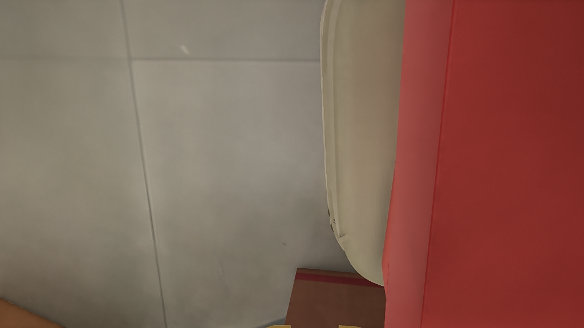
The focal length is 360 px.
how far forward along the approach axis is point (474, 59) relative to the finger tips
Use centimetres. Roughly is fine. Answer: 1 centimetre
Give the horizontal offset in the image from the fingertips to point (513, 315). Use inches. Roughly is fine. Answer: Right: 2 inches
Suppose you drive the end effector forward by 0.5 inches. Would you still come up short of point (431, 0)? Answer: Yes
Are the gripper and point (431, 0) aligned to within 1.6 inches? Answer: No
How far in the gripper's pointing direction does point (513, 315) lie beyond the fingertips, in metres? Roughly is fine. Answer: 0.01 metres
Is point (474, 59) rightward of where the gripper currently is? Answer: Yes
